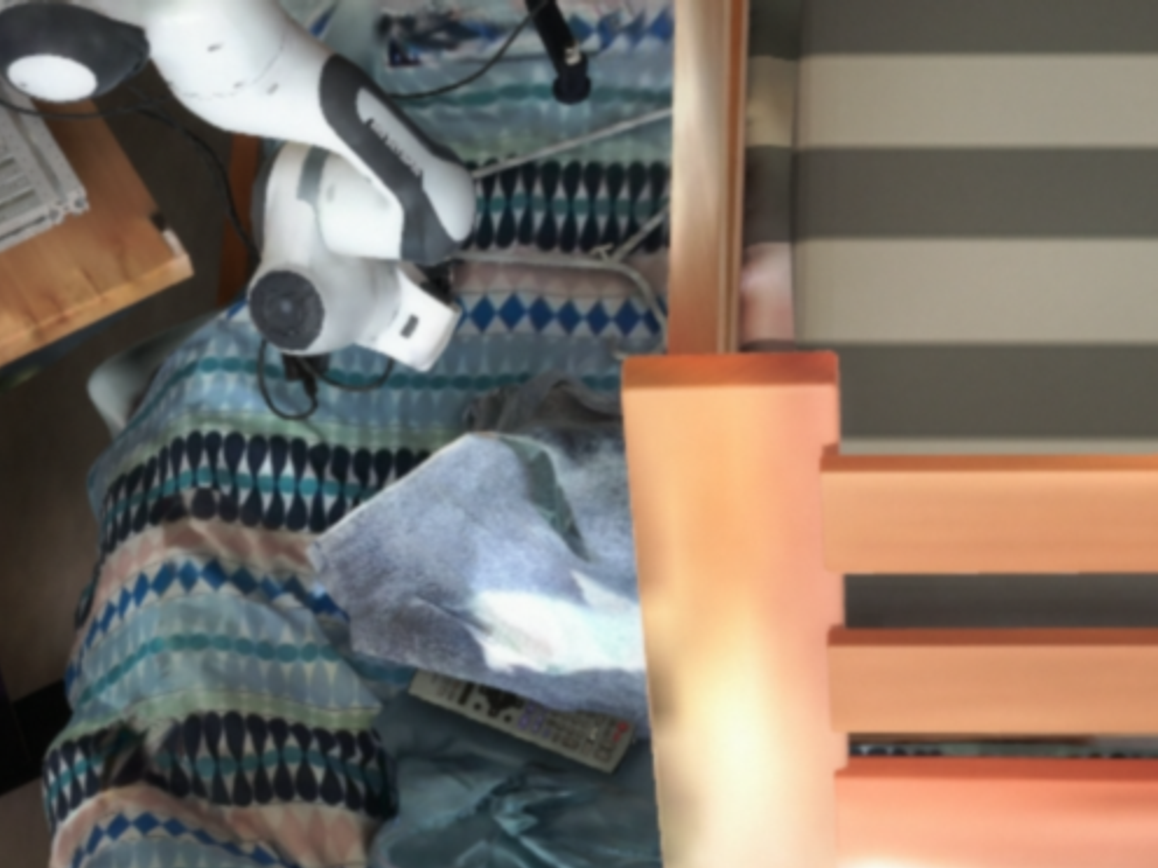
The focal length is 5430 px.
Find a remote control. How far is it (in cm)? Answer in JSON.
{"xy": [610, 740], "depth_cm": 450.5}
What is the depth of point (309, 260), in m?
4.474
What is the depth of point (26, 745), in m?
5.237
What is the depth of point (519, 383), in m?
4.720
